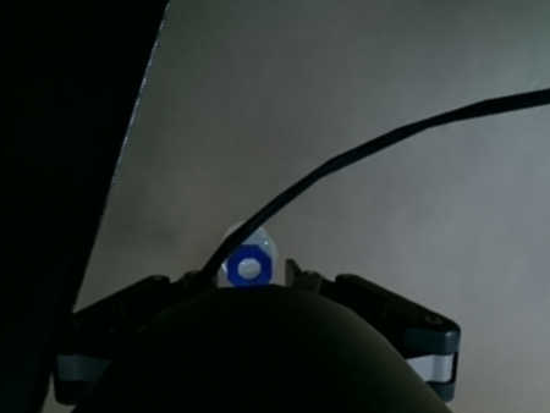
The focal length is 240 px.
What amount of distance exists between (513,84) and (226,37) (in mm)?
325

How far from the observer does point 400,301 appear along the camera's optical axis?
0.330 ft

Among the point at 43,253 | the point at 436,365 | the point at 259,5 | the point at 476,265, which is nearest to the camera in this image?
the point at 436,365

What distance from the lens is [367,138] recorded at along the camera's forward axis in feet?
0.962

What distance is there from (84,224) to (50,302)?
0.107m

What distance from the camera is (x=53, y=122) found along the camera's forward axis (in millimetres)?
199

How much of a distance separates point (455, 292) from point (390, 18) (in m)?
0.325

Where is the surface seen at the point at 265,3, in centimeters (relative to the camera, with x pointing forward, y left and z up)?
(27.6, 1.6, 21.5)

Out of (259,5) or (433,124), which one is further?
(259,5)

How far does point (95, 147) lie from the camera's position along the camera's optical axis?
26.2cm

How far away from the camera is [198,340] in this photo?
29 mm

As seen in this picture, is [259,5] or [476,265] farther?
[476,265]

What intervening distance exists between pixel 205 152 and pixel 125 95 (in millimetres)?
135

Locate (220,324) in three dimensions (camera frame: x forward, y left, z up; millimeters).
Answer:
(32, 8, -18)

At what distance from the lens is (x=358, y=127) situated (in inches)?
11.48

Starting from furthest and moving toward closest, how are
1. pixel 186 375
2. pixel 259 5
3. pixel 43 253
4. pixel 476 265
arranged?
pixel 476 265, pixel 259 5, pixel 43 253, pixel 186 375

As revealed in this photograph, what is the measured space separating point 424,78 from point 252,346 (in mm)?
353

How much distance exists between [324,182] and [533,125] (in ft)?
0.803

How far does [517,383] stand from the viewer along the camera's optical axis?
324mm

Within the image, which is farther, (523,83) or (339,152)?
(523,83)

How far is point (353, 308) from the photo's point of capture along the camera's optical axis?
12.5cm

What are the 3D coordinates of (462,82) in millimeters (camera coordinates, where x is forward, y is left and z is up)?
(306, -202, 133)

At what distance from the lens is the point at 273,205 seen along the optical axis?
0.291ft
